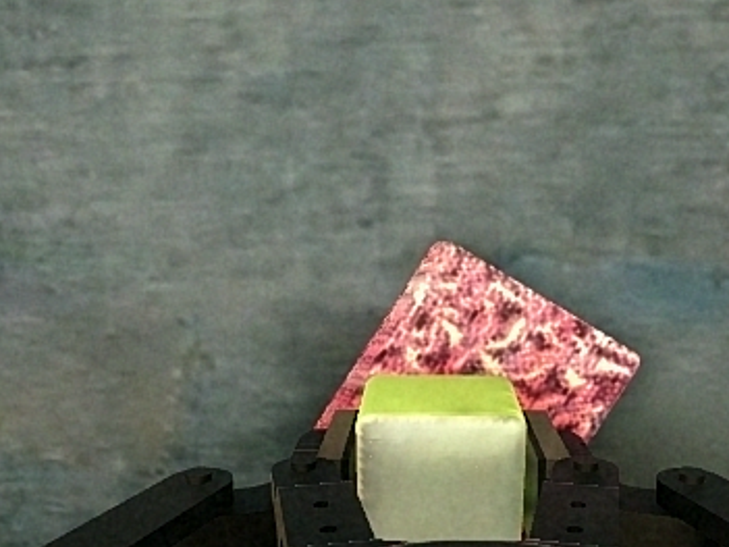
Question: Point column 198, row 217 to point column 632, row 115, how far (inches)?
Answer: 4.4 inches.

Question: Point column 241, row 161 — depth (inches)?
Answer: 8.5 inches.

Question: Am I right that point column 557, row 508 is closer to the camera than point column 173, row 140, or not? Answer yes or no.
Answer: Yes.

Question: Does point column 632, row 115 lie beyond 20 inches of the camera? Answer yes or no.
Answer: No.

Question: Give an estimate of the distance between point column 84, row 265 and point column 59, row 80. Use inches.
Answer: 1.8 inches.

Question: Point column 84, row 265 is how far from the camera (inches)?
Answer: 8.7 inches.

